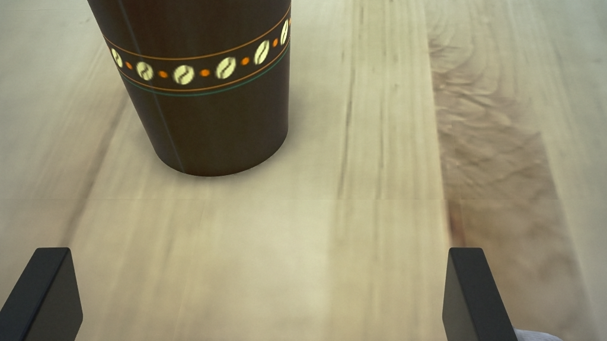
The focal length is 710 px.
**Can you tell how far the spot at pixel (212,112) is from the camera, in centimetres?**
Approximately 26.4 cm

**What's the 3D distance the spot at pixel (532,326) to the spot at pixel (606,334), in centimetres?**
Approximately 2.3 cm

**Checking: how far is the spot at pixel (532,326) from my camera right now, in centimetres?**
Approximately 22.9 cm

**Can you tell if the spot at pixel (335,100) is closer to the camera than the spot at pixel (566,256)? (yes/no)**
No

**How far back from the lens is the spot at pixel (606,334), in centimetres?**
Approximately 22.5 cm

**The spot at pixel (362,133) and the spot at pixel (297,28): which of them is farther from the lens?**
The spot at pixel (297,28)

